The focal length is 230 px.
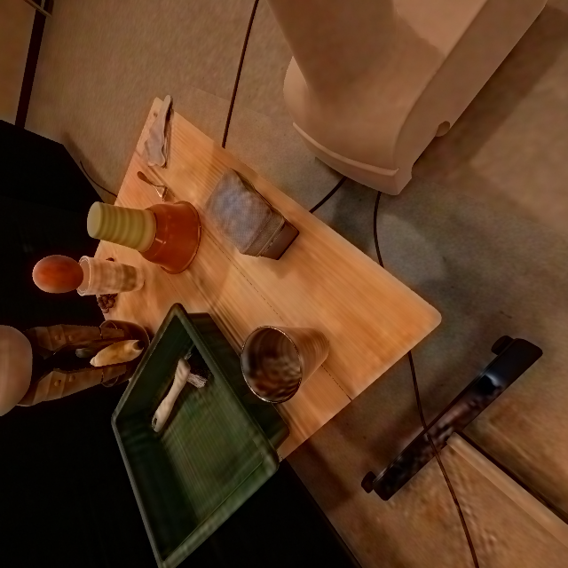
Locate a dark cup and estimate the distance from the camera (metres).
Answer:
(263, 357), 0.271 metres

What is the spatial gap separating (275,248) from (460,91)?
1.837ft

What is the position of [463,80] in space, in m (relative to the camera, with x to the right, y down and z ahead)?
(0.372, -0.421, 0.466)

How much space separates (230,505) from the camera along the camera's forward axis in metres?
0.285

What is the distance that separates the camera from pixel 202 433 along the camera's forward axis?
41.6 cm

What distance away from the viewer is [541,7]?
47.7 cm

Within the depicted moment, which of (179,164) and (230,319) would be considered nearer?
(230,319)

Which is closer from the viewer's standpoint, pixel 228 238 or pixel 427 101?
pixel 228 238

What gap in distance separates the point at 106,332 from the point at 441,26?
73.4 cm

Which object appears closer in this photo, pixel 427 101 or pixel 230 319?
pixel 230 319

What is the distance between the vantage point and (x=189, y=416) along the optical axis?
438mm

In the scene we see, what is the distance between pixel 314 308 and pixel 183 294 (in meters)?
0.302

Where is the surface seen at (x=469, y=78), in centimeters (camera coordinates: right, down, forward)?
(39.3, -43.4, 47.7)

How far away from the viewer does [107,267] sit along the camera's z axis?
490 mm

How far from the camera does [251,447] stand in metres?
0.355

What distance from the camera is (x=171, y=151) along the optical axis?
1.724 feet

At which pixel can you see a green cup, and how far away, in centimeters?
(124, 224), 38.0 centimeters

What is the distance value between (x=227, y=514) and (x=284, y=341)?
0.229 meters

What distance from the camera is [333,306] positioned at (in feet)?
0.982

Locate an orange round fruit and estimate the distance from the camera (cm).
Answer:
(53,277), 42.0 cm

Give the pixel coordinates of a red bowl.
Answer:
[182, 228]

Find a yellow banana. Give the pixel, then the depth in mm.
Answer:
(134, 349), 305 mm

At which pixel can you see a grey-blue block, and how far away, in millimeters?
(237, 198), 300 millimeters
